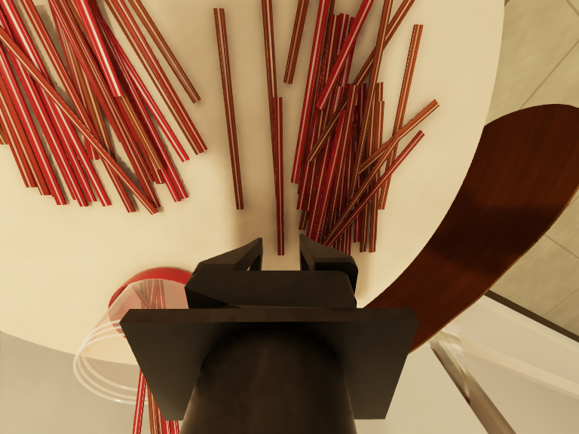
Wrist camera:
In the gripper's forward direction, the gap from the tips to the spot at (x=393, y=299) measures 19.6cm.
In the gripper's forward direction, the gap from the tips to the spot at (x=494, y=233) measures 16.7cm.
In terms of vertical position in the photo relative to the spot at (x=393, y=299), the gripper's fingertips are further up.
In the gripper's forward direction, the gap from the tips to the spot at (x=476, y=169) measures 23.7cm.
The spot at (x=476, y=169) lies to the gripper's right.
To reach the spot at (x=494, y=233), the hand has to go right.
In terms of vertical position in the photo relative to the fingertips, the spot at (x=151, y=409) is further down.
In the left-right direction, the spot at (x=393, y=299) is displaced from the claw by 21.9cm right.
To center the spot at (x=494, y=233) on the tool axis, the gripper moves 33.5cm right and 8.8cm down.
